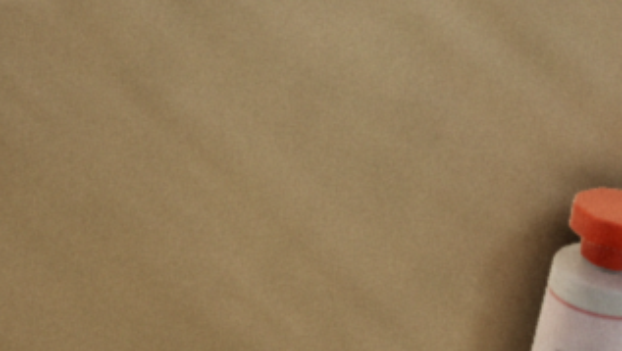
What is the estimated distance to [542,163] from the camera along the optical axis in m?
0.225

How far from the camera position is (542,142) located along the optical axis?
0.224m

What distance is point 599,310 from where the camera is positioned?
8.31 inches

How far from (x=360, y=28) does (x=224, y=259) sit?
1.95 inches

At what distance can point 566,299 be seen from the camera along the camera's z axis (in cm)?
21.4

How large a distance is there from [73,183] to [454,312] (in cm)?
7.2

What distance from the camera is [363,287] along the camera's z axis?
23.5cm

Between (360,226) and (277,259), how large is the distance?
0.64 inches

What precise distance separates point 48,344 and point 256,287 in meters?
0.041

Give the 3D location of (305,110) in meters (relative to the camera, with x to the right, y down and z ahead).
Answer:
(-0.001, -0.011, 0.228)

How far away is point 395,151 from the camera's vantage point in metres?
0.228

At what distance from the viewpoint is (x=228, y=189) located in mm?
233

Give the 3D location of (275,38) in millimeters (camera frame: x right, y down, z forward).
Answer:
(-6, -24, 225)

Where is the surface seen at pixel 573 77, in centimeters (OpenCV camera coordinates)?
(4.6, -1.7, 22.1)

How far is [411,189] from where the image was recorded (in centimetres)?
22.9

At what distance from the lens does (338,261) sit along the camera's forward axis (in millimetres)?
235
